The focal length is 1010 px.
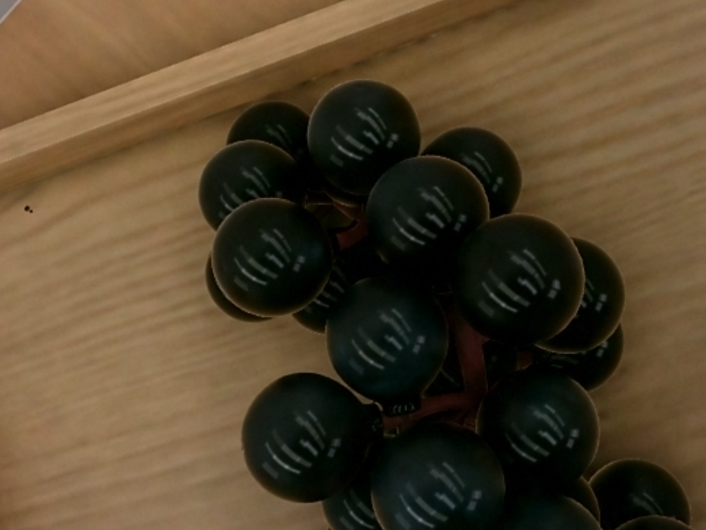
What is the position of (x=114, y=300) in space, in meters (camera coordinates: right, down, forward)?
(-0.054, 0.008, 0.233)

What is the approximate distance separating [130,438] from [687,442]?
12.0 centimetres

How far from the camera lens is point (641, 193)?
204 millimetres

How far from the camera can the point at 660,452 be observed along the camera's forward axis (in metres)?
0.198

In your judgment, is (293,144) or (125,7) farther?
(125,7)

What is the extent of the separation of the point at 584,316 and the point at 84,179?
0.126 metres

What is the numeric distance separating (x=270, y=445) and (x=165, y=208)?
9.0 cm

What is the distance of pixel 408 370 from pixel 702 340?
0.236 ft

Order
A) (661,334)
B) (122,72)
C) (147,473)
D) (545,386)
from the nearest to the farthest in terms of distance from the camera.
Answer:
(545,386), (661,334), (147,473), (122,72)

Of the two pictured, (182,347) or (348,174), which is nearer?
(348,174)

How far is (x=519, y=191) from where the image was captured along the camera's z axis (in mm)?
188

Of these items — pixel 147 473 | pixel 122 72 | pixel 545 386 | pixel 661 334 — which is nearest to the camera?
pixel 545 386

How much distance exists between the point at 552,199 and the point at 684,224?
0.027 metres

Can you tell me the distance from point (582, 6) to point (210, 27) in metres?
0.089

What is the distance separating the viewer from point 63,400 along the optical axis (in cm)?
23.4

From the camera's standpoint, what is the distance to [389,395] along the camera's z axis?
0.534 ft

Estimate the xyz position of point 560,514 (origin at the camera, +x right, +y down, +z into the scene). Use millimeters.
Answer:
(31, 37, 150)

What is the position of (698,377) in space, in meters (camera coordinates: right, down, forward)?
(0.069, 0.022, 0.198)

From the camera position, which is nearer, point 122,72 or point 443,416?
point 443,416

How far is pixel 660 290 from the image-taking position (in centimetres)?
20.1

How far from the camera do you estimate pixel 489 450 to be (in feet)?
0.504

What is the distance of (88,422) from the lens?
0.759 ft

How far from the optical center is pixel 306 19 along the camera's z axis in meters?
0.211
